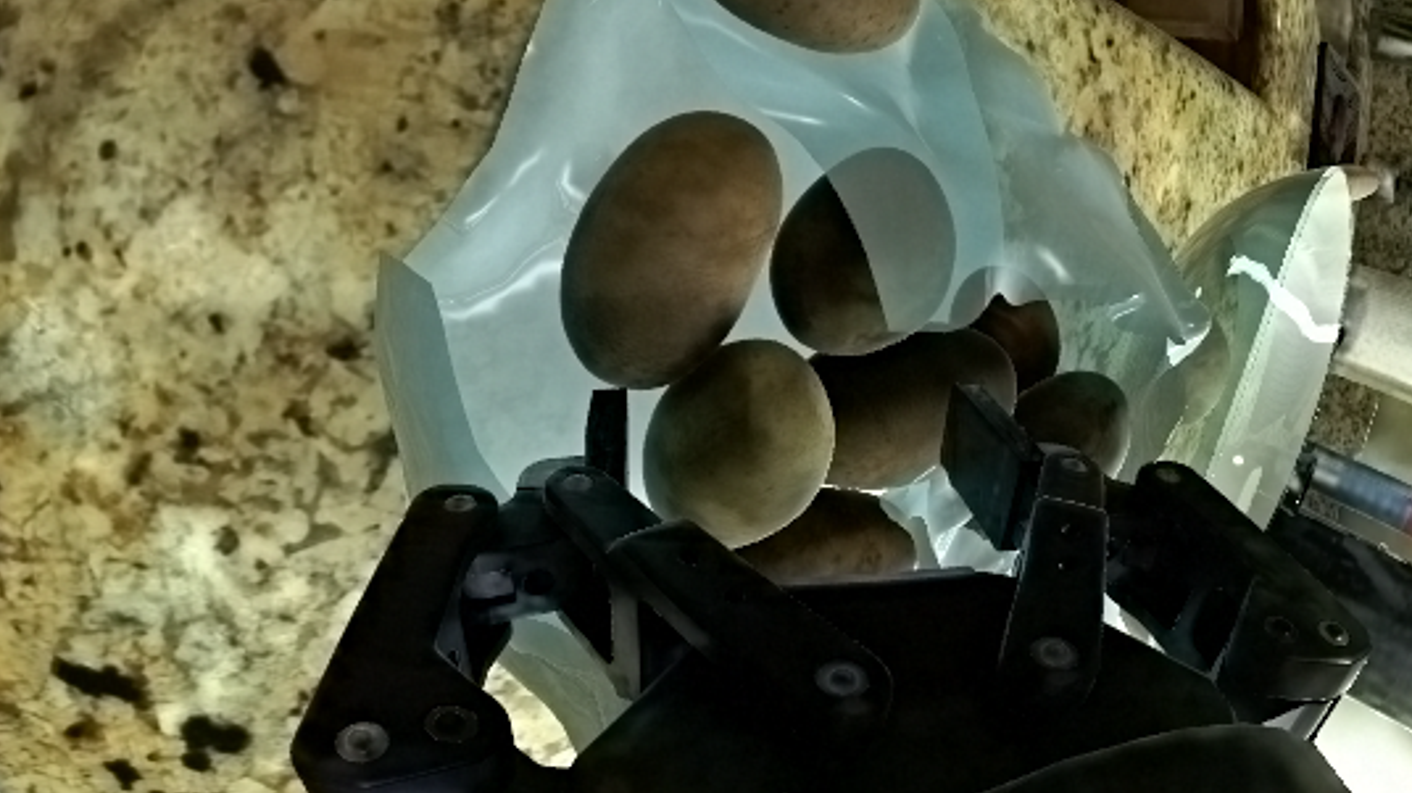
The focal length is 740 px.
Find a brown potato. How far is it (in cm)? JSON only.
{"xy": [744, 454], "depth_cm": 16.3}
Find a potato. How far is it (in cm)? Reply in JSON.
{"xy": [820, 1], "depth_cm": 16.3}
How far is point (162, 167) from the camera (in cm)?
13.5
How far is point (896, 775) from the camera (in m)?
0.063
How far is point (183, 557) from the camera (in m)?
0.161
